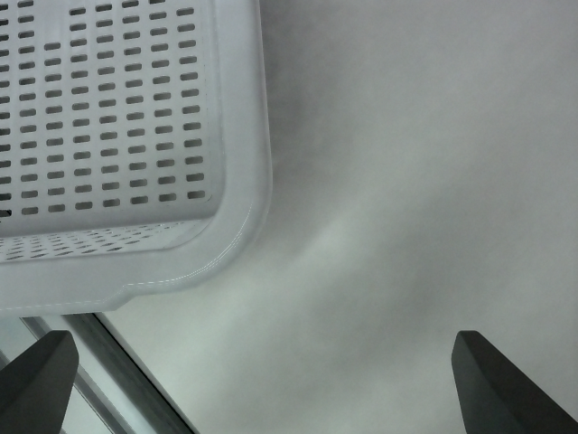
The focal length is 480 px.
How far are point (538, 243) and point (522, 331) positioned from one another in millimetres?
46

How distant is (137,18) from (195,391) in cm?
21.7

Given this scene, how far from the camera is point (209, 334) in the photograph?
0.264m

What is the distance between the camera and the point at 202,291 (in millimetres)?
267

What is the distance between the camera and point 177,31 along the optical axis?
27.1 centimetres

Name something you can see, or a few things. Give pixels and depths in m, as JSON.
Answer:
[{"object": "white plastic basket", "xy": [151, 254], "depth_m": 0.157}]

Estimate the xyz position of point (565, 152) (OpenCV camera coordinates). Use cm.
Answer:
(14.4, -3.4, 25.1)

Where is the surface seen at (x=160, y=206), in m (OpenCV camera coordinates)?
(-0.070, -0.006, 0.262)

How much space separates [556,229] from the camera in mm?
248

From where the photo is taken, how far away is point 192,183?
0.261m

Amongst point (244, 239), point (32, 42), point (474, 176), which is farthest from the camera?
point (32, 42)

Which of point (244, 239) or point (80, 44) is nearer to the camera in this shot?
point (244, 239)

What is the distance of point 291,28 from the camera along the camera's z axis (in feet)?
0.902

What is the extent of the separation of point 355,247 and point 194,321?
0.318ft

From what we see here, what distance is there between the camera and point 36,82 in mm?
278

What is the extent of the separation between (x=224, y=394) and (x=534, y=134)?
0.705 ft

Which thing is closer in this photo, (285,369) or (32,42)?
(285,369)

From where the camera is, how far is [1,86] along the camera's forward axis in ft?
0.961
